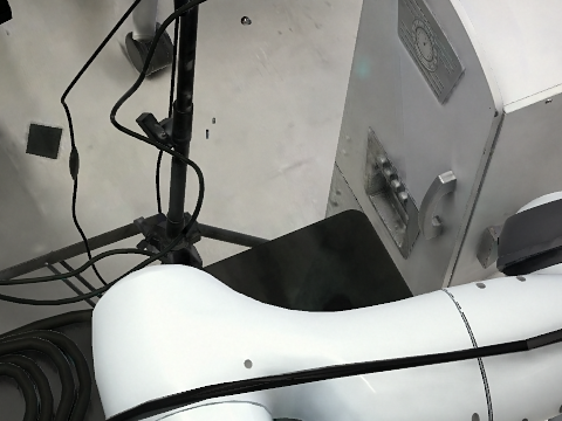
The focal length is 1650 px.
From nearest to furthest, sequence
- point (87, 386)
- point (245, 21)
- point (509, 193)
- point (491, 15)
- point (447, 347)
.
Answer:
point (447, 347) < point (245, 21) < point (87, 386) < point (491, 15) < point (509, 193)

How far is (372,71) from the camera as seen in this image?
1.868 metres

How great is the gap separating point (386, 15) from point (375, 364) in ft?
2.582

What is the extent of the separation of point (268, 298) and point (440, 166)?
0.275 meters

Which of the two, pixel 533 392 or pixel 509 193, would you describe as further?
pixel 509 193

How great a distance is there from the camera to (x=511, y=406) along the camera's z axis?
111.0 cm

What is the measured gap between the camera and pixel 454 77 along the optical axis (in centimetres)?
165.2

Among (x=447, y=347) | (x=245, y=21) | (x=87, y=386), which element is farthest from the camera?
(x=87, y=386)

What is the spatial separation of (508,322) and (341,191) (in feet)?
3.369

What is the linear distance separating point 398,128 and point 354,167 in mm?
201

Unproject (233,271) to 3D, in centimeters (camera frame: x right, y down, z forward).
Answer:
(-4.7, 6.1, 164.0)

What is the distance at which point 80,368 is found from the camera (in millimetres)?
1557

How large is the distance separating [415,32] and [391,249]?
1.310 ft

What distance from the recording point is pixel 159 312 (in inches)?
43.81

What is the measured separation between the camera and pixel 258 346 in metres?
1.102

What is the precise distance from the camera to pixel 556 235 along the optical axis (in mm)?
1204

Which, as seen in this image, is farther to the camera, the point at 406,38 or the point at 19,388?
the point at 406,38

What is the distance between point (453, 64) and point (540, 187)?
223 mm

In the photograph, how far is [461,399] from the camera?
1098 millimetres

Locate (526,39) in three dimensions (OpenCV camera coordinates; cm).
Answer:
(24.5, -17.1, 165.0)

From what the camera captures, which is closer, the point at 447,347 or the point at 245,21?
the point at 447,347

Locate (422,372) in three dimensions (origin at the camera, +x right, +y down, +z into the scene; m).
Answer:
(0.093, 0.107, 1.094)

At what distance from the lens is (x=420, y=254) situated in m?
1.937
